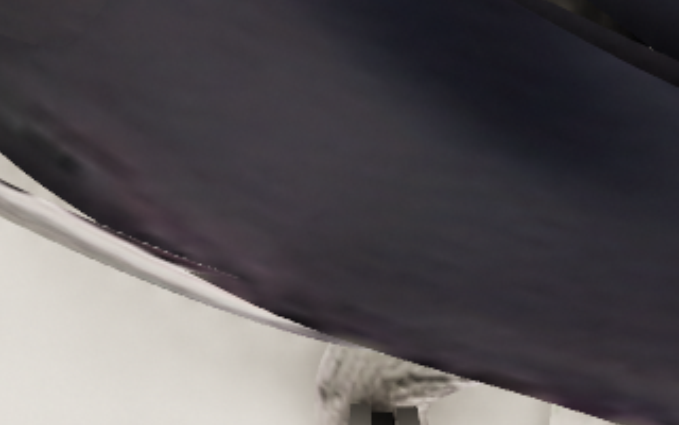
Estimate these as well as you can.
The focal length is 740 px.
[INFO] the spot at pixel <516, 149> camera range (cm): 9.0
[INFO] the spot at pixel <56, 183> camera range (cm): 10.4
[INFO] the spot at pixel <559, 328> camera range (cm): 9.4
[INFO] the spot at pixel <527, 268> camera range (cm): 9.3
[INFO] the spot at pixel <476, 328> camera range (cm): 9.5
